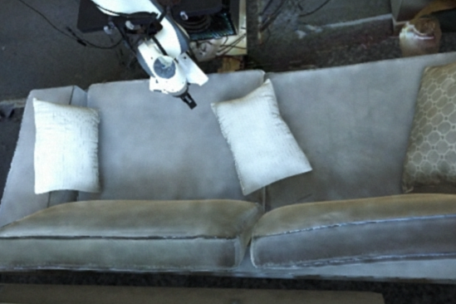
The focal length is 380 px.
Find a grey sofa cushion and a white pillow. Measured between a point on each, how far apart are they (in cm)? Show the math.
Grey sofa cushion: pixel (441, 238), depth: about 93.2 cm
White pillow: pixel (61, 126), depth: about 155.0 cm
Offset in the image plane: about 130.0 cm
Depth offset = 155.0 - 93.2 = 61.8 cm
Distance = sqrt(offset in the image plane^2 + depth offset^2) = sqrt(130.0^2 + 61.8^2) = 143.9 cm
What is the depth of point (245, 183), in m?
1.476
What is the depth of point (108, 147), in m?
1.714
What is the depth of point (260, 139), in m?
1.456
